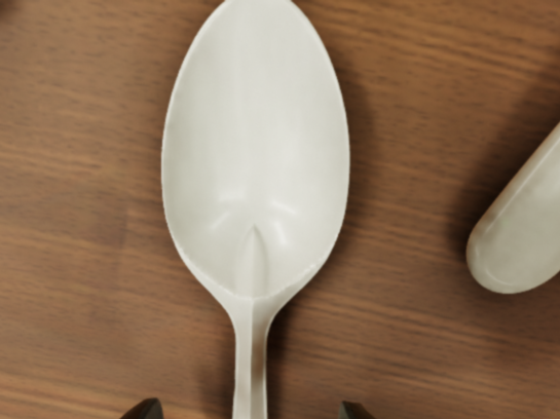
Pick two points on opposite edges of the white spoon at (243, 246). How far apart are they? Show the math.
Real span ≈ 3.3 cm
Edges: (175, 246), (332, 246)
Span in pixels = 332 − 175 = 157 px
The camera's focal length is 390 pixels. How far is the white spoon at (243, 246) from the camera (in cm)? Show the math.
Depth = focal length × real span / span in pixels = 390 × 3.3 / 157 = 8.2 cm
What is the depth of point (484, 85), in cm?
7.9
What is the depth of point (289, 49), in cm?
6.5
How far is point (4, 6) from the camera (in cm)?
7.8
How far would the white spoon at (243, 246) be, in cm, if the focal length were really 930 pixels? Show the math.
Depth = focal length × real span / span in pixels = 930 × 3.3 / 157 = 19.5 cm
